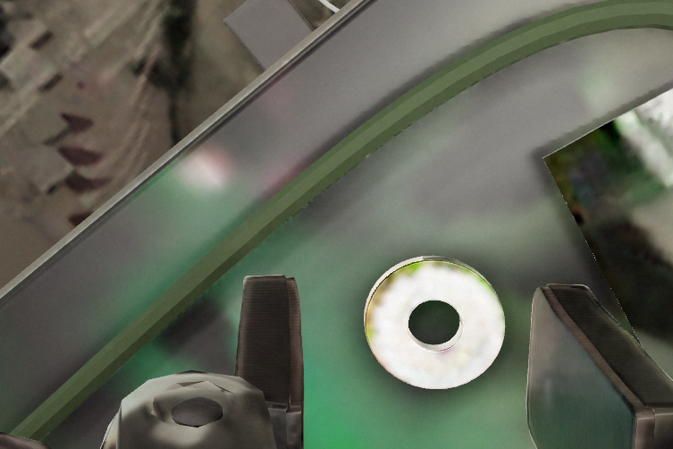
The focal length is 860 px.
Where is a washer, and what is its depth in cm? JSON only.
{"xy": [487, 334], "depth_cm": 13.5}
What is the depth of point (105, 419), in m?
0.141
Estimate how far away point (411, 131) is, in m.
0.130
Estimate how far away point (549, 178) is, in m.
0.132
